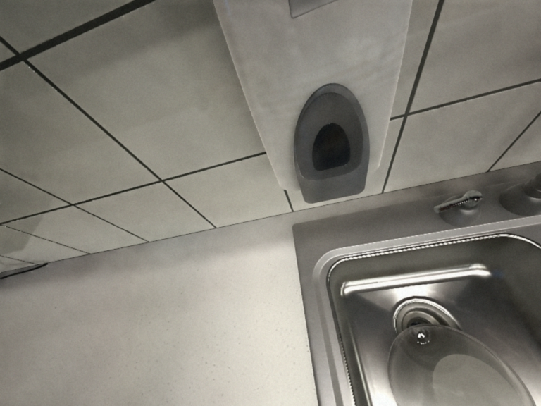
* **spatial distance the faucet handle at (476, 197) to point (532, 216):** 12.5cm
* **closest between the faucet handle at (476, 197) and point (351, 181):** point (351, 181)
* **the dispenser at (326, 140) depth from viewpoint:** 18.3cm
